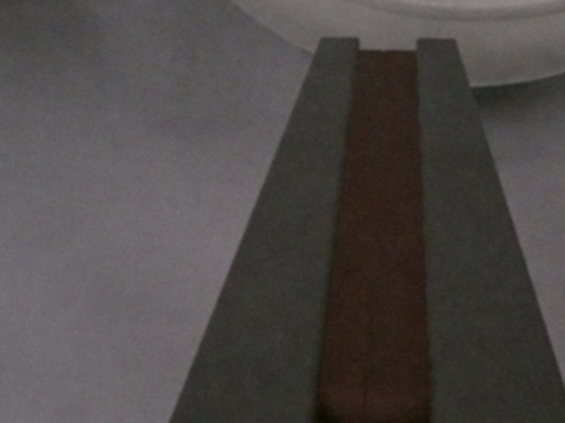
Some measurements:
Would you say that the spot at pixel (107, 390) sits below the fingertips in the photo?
yes

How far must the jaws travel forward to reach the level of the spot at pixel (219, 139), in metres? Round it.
0.12 metres

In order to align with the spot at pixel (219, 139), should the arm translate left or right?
left

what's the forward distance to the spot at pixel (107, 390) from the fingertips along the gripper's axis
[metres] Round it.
0.08 metres

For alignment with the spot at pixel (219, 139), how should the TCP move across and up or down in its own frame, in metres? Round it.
0.04 metres left, 0.04 metres down

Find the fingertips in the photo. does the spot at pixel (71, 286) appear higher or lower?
lower

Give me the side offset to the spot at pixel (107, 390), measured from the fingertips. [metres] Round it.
0.06 metres left

